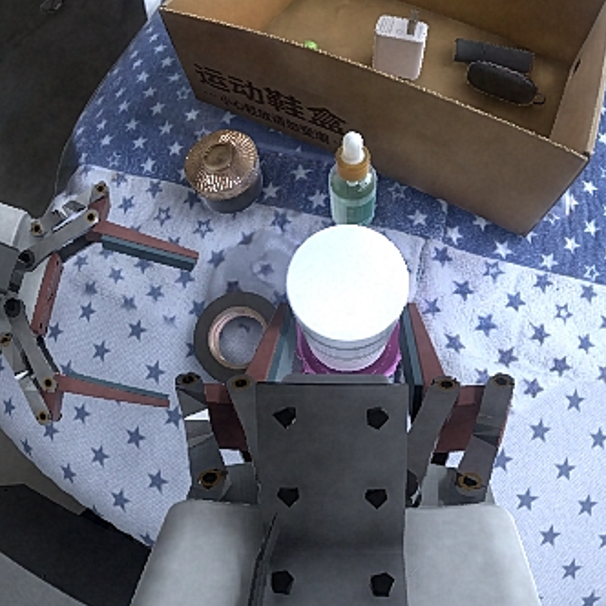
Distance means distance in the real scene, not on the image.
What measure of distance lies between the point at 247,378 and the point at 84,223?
156mm

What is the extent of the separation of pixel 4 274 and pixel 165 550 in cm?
16.8

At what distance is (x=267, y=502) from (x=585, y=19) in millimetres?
418

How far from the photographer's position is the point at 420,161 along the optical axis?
10.94 inches

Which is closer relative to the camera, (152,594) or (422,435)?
(152,594)

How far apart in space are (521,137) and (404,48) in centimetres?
15.6

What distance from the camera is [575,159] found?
0.20 metres

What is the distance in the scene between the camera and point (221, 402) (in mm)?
144

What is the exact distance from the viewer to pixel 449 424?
0.455ft

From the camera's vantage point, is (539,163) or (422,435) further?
(539,163)

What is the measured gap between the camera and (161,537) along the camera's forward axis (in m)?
0.09

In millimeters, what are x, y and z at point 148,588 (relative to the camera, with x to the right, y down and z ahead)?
(-32, 58, 76)

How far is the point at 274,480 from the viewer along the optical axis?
0.08m

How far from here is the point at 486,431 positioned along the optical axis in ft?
0.39

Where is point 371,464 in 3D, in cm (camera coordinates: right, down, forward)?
(1.2, 3.0, 7.8)

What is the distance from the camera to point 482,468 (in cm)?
10.5

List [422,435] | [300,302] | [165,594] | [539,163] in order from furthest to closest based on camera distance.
1. [539,163]
2. [300,302]
3. [422,435]
4. [165,594]

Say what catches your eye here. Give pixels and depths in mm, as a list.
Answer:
- green dropper bottle [351,203]: 269 mm
- dark tape roll [227,307]: 292 mm
